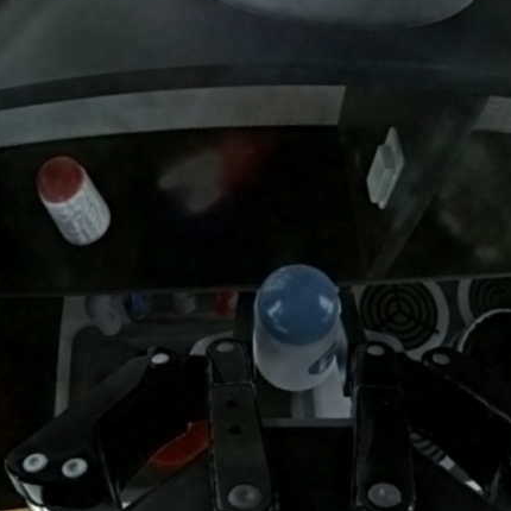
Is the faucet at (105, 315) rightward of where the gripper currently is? No
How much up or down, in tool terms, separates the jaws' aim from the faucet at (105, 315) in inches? 2.9 down
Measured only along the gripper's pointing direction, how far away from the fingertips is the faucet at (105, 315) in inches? 5.1
